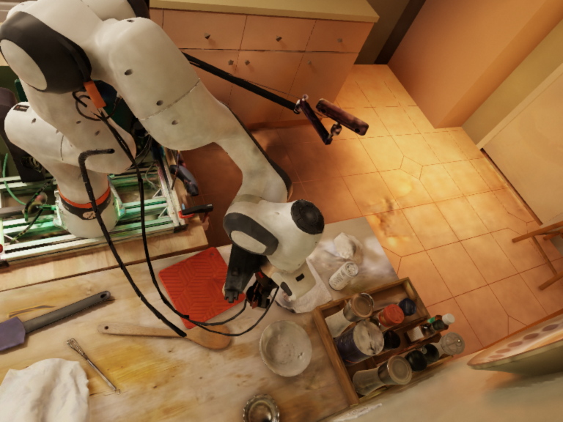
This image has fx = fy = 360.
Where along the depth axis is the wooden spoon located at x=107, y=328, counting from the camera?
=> approx. 894 millimetres
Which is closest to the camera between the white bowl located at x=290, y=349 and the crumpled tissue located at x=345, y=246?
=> the white bowl
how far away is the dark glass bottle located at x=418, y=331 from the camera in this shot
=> approx. 1057 millimetres
